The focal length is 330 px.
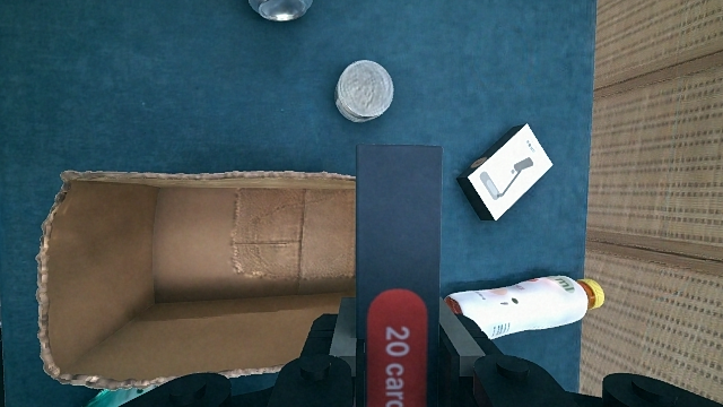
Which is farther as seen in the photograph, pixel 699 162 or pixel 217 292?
pixel 699 162

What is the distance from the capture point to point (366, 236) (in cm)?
6.7

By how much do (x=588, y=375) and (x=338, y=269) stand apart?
886mm

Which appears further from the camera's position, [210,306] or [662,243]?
[662,243]

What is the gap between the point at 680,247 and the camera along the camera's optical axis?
2.634 ft

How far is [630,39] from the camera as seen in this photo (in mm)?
1016

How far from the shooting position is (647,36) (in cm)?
96.6

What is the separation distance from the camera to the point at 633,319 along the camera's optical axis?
83.7cm

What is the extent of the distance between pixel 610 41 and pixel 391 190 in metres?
1.404

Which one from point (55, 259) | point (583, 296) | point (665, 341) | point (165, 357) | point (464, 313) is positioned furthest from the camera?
point (665, 341)

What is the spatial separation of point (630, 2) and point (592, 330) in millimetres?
1009

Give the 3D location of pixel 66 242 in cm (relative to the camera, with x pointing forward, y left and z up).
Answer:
(20.6, 18.5, -2.4)

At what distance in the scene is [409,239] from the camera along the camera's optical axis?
67 mm

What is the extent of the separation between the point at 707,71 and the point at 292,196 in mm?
1081

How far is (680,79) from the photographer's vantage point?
2.854 ft

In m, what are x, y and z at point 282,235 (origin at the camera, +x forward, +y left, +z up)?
(0.373, 0.089, -0.036)

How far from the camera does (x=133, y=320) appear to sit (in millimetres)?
293
